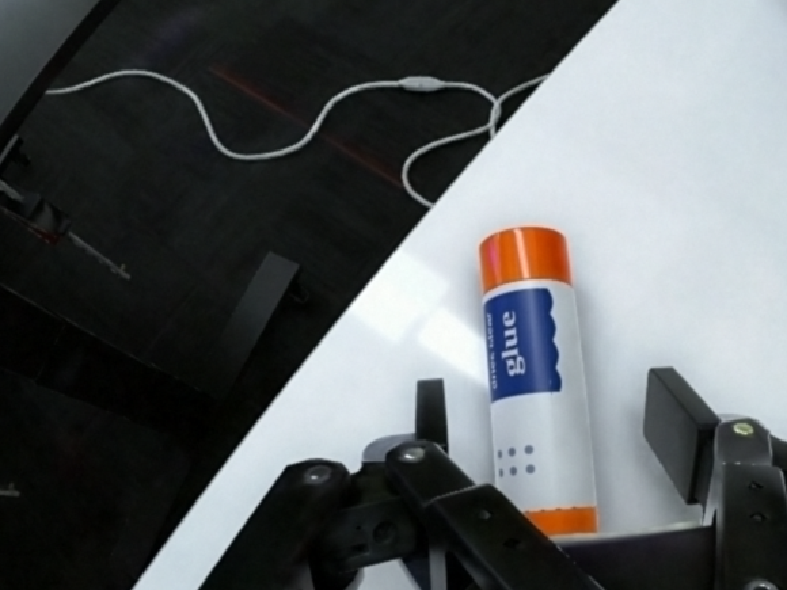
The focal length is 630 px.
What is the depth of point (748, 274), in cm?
20.0
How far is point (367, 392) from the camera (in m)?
0.19
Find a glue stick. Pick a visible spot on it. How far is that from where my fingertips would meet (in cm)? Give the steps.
Where the fingertips would meet: pixel (544, 399), depth ≈ 17.4 cm
Glue stick: pixel (547, 465), depth ≈ 15.8 cm
Ahead = object depth - fingertip depth = 15.8 - 17.4 = -1.6 cm
Right of the fingertips ≈ -0.2 cm
Down from the fingertips ≈ 1.6 cm
Distance = sqrt(ahead^2 + right^2 + down^2) = sqrt((-1.6)^2 + (-0.2)^2 + 1.6^2) = 2.3 cm
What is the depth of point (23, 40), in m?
0.34
